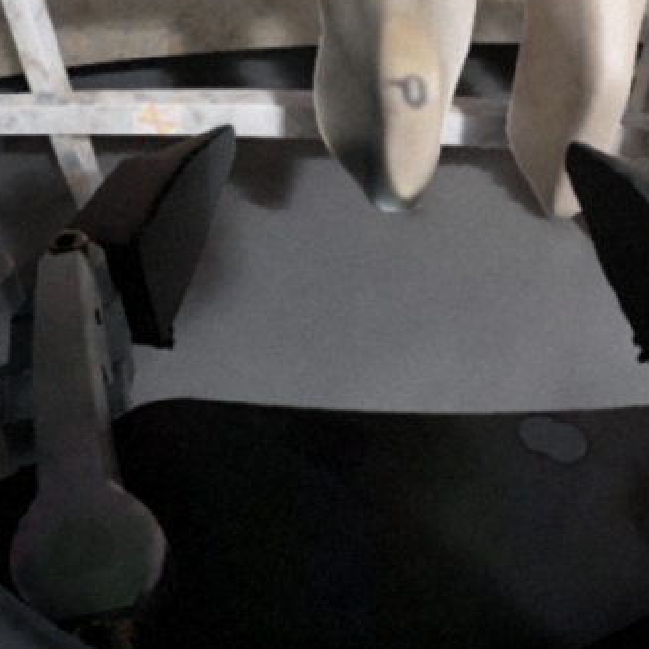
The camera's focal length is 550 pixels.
1. Looking at this photo, what's the depth of point (361, 457)? Measure in inches. Leave out the unit.
1.8
2. Looking at this photo, what's the depth of point (186, 458)? Measure in inches. Leave out the unit.
1.8
3. Looking at this photo, what's the depth of point (595, 14)? Measure in inches. Leave out the unit.
6.8
4. Looking at this photo, what's the depth of point (47, 480)? Measure in inches. Leave out the unit.
1.4
5. Looking at this photo, what's the depth of point (342, 32)? Measure in inches. Leave out the unit.
7.7
6. Looking at this photo, what's the depth of point (431, 610)? Measure in inches. Leave out the unit.
1.4
7. What's the depth to point (227, 435)? Measure in inches. Leave out the unit.
1.9
